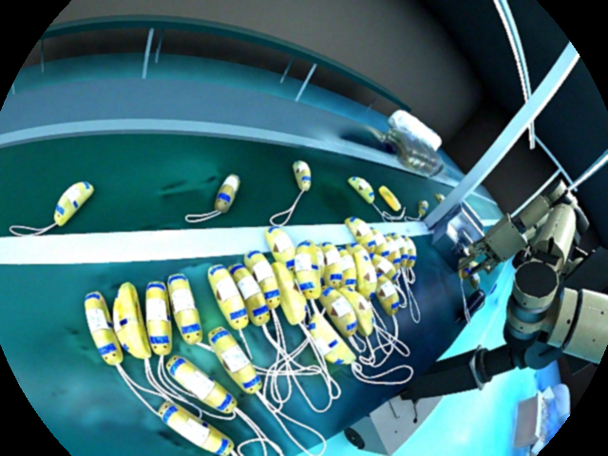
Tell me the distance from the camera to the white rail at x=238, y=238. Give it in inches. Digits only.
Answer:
13.4
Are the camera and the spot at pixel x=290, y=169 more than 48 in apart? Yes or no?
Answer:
no
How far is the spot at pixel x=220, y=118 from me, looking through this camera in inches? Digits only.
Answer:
20.6
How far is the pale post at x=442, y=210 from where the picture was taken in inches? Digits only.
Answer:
24.4
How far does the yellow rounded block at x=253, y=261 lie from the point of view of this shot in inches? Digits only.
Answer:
11.9
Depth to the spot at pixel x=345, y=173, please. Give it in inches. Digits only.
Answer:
25.2
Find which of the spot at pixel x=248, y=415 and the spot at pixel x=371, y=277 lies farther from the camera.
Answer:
spot at pixel x=371, y=277
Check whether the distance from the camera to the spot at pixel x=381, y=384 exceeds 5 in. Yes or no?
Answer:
yes
